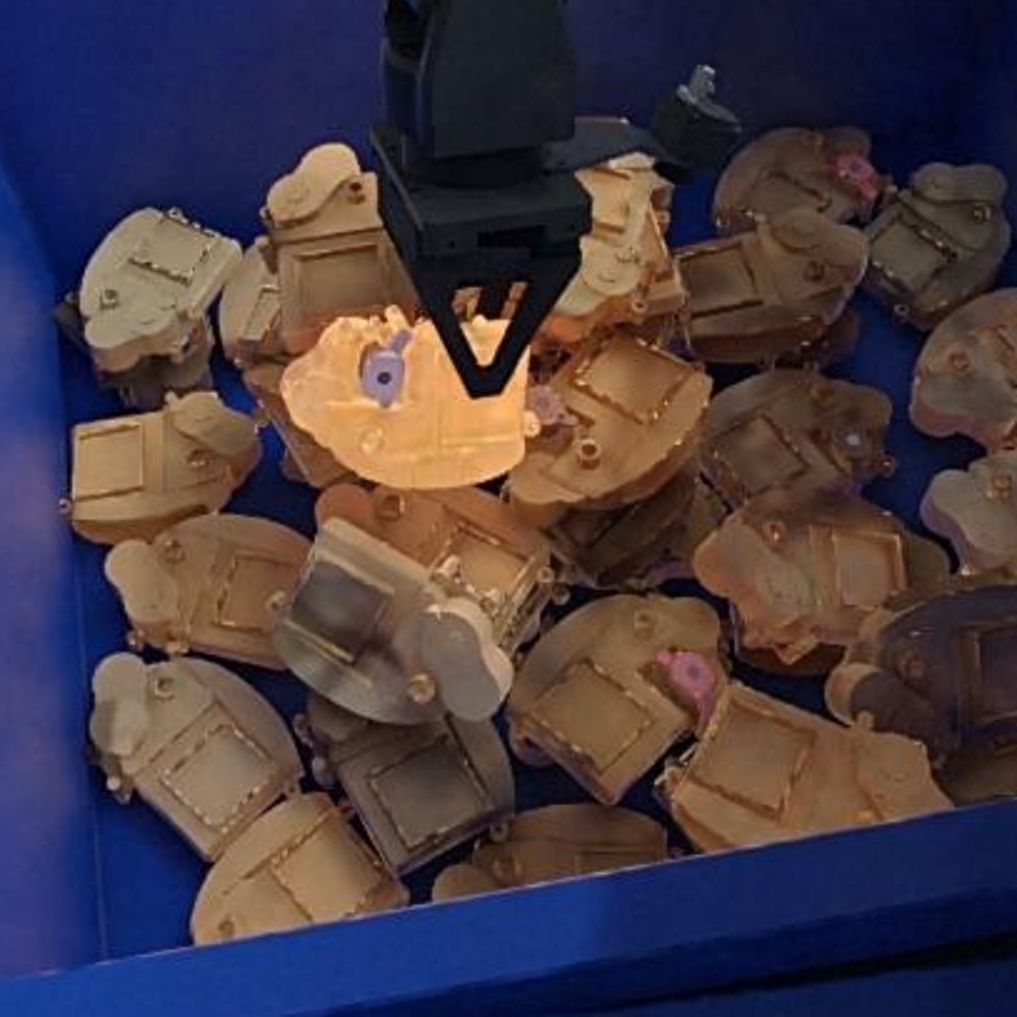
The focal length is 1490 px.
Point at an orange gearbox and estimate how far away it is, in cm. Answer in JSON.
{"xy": [406, 421], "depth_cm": 62.6}
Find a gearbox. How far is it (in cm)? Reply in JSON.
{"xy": [768, 545], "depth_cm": 66.9}
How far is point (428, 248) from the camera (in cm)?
54.1
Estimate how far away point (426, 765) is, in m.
0.652
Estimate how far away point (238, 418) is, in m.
0.792
